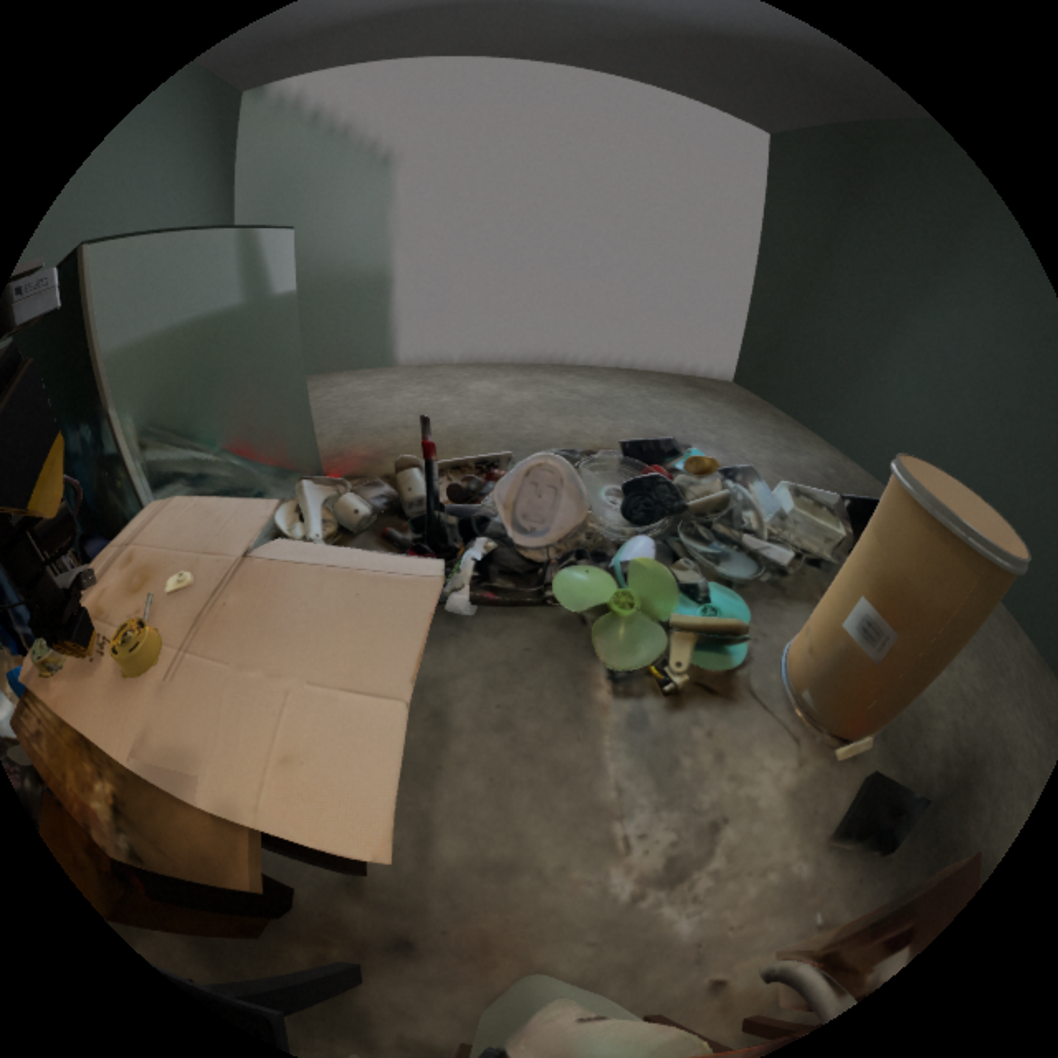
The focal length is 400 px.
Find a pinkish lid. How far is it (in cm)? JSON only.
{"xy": [544, 491], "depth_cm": 121.4}
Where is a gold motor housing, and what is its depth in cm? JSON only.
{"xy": [123, 650], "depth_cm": 29.5}
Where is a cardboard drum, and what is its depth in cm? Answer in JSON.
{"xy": [880, 648], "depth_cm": 60.0}
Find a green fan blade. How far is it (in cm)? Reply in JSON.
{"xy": [633, 632], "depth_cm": 99.5}
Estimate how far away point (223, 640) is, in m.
0.381
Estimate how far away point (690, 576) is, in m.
1.179
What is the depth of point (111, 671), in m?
0.293
